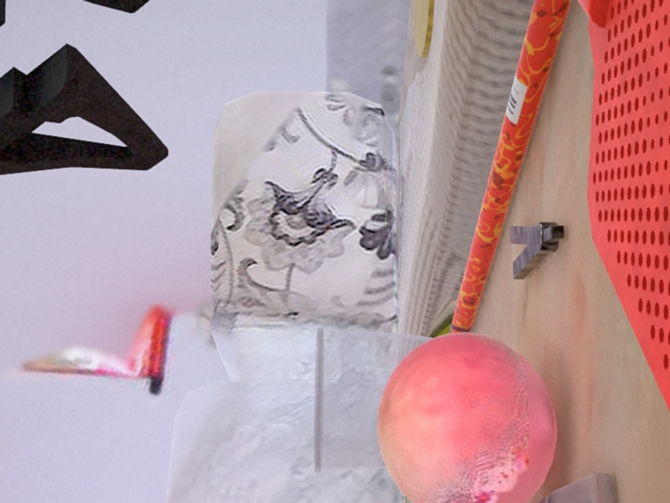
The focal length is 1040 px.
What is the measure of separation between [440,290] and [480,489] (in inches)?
48.49

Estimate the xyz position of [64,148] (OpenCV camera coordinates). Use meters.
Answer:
(-0.107, -0.041, 0.412)

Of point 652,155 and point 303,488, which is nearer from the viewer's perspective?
point 652,155

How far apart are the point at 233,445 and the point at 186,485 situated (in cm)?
11.4

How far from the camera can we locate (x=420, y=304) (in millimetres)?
1704

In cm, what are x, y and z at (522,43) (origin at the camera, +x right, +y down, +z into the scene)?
(18.5, -20.6, 103.5)

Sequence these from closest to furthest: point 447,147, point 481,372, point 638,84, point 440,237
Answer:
point 638,84
point 481,372
point 447,147
point 440,237

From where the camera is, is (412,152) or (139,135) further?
(412,152)

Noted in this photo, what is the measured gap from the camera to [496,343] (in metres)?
0.403

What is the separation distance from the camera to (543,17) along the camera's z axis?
39.2 cm

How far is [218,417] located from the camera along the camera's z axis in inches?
79.58

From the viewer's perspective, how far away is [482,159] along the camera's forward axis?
4.090ft

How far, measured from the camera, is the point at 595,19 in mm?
317

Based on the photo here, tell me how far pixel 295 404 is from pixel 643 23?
179.5 cm

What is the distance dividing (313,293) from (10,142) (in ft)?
5.636

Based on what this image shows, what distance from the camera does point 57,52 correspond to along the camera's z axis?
37.0 centimetres

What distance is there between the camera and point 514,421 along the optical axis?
37.9 cm
